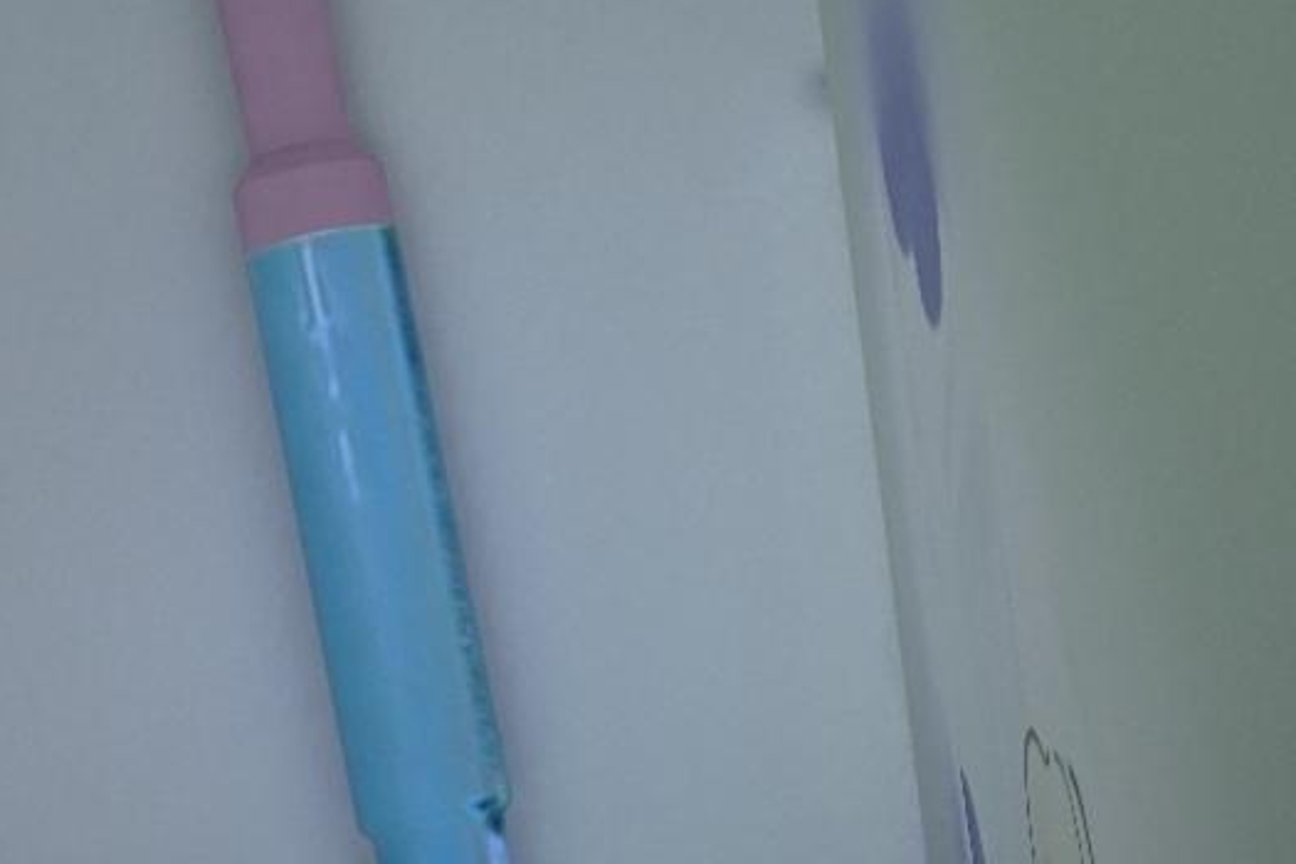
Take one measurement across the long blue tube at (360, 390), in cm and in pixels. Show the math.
True size: about 3.2 cm
Edges: (274, 408), (426, 377)
Size in the image = sqrt((426 - 274)^2 + (408 - 377)^2) = 155 px
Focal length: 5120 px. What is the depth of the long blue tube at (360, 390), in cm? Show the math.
Distance = focal length * true size / size in the image = 5120 * 3.2 / 155 = 105.7 cm
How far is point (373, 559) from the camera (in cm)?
104.1
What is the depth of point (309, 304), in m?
1.05
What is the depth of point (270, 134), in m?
1.06
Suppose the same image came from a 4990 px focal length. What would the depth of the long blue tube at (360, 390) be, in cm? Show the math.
Distance = focal length * true size / size in the image = 4990 * 3.2 / 155 = 103.0 cm
